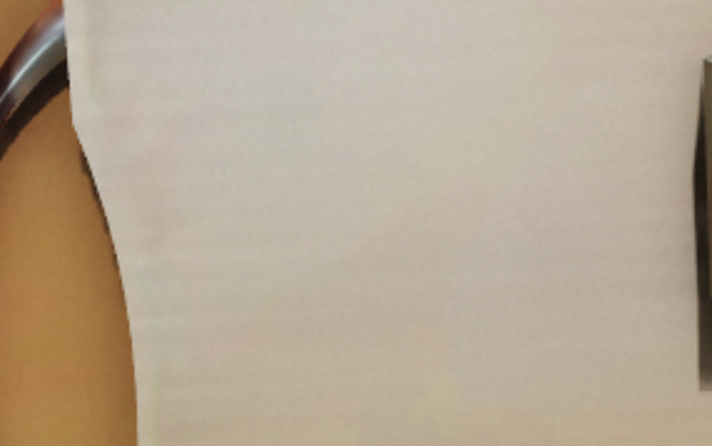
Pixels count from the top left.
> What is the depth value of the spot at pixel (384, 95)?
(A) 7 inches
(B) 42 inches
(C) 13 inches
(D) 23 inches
A
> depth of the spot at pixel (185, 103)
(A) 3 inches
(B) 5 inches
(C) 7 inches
C
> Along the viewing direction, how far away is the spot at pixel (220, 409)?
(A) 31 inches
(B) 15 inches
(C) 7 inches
C
